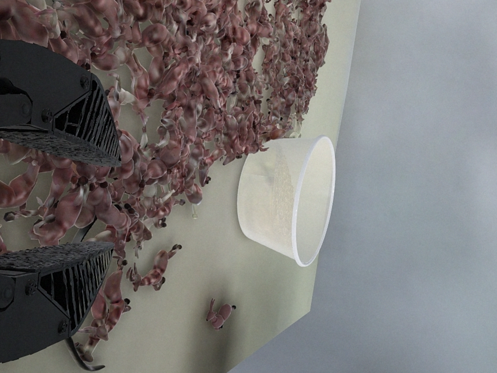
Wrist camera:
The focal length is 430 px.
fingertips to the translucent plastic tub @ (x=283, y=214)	24.4 cm
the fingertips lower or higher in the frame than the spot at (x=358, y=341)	higher
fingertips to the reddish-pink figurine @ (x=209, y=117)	16.7 cm
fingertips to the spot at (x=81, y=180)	4.5 cm
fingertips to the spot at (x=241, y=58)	22.0 cm
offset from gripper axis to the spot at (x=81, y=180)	left: 3.0 cm and up: 1.4 cm
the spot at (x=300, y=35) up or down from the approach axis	up
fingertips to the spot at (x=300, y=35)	40.6 cm
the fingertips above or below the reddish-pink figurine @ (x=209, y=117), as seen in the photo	below
